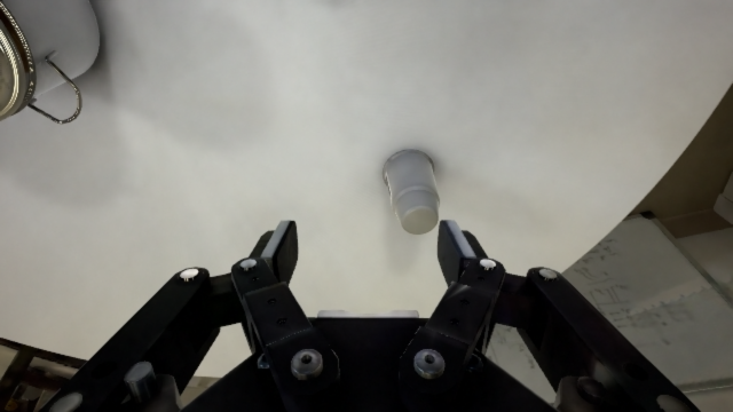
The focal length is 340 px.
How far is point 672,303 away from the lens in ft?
3.543

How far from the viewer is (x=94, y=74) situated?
0.250 metres

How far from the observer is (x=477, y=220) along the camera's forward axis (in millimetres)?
349

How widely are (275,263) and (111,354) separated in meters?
0.055

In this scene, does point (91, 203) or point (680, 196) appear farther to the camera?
point (680, 196)

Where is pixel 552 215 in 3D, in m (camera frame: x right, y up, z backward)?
(0.190, -0.010, -0.348)

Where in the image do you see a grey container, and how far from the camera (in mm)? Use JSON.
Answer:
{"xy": [403, 182], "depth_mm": 266}

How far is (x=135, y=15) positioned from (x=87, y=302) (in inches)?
14.09

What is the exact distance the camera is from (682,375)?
951mm

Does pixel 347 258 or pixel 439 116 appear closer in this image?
pixel 439 116

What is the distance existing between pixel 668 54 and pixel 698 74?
0.116 ft

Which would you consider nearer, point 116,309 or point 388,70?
point 388,70

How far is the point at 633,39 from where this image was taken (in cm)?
24.6

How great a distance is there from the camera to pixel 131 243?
1.162 feet

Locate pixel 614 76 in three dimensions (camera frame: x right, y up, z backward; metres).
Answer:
(0.191, 0.100, -0.262)

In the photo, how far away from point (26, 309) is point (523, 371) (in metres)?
1.185

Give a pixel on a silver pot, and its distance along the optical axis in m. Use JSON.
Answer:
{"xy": [54, 41], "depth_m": 0.194}

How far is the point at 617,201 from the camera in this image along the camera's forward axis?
33.9 centimetres

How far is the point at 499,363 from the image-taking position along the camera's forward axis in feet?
3.610
